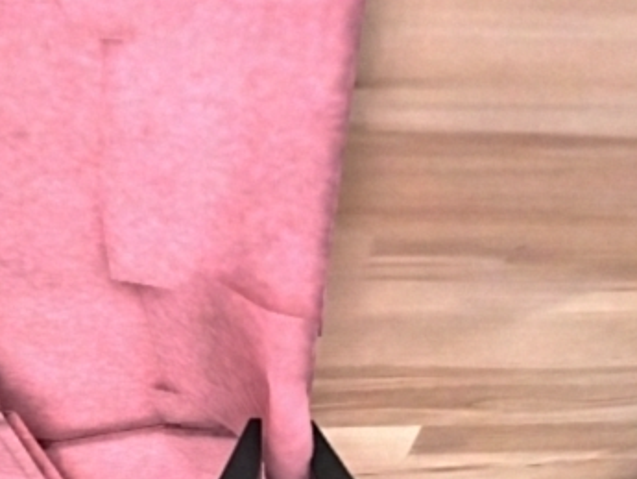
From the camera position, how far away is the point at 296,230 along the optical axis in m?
0.105

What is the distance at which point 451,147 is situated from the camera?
0.136 metres

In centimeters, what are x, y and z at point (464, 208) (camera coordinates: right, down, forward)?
(5.0, -0.9, 14.9)

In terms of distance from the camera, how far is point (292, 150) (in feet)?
0.330

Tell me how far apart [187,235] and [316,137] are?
0.159 ft

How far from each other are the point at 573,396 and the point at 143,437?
0.794 ft

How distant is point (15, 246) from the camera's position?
0.111 meters

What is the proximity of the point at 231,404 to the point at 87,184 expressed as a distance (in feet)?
0.302

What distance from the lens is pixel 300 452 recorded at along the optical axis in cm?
8.3

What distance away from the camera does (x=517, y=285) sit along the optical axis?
173 millimetres

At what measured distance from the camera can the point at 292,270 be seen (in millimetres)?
105

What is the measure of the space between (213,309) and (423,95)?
0.094 m

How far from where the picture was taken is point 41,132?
9.9 cm

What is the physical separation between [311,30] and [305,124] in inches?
0.79

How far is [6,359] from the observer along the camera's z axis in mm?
133

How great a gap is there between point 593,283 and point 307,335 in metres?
0.148

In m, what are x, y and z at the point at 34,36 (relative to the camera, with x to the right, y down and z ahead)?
(-0.076, -0.052, 0.091)

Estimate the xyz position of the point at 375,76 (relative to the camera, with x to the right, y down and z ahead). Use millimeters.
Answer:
(14, -46, 121)
